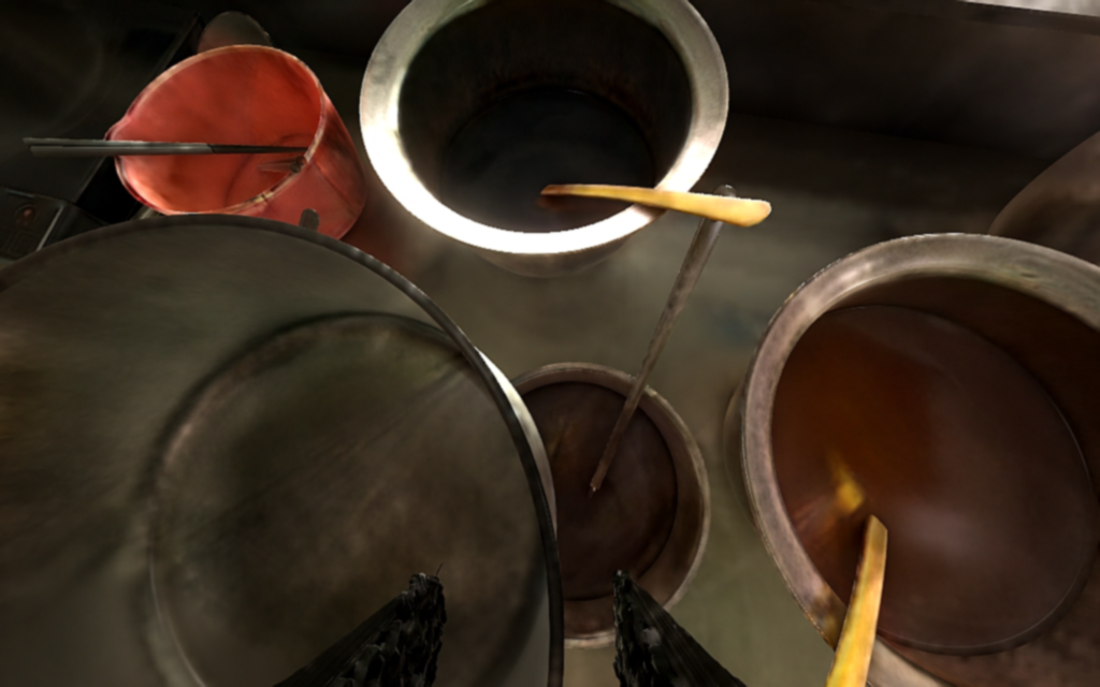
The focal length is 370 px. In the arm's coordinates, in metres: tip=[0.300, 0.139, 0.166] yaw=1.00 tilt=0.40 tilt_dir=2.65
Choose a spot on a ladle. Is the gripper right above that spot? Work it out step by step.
Ladle: pixel (679, 298)
Going straight down, the gripper lands at: (543, 530)
Offset right in the picture ≈ 0.090 m
Offset up in the picture ≈ 0.130 m
Picture right, in the arm's axes = (cos(yaw), sin(yaw)) = (cos(1.00), sin(1.00)) = (0.540, 0.841)
Picture up, in the arm's axes = (-sin(yaw), cos(yaw)) = (-0.841, 0.540)
Move = offset right · picture right + offset up · picture up = 0.090 · (0.540, 0.841) + 0.130 · (-0.841, 0.540) = (-0.061, 0.146) m
New position = tip + move = (0.300, 0.139) + (-0.061, 0.146) = (0.239, 0.285) m
Length of the move = √((-0.061)² + 0.146²) = 0.158 m
Lined up (within 0.02 m)? 0.158 ≥ 0.02, so no
